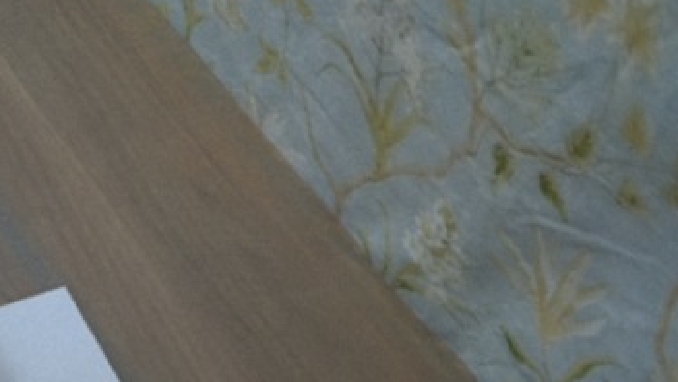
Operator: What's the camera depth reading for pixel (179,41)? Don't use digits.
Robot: five feet
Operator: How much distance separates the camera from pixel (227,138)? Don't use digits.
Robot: four feet
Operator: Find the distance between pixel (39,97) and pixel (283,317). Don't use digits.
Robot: one foot
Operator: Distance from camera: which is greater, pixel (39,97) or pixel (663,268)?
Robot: pixel (39,97)
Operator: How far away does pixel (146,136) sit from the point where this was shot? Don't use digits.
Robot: four feet
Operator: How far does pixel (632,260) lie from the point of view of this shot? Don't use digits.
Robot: three feet
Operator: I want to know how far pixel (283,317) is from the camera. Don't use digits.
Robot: four feet
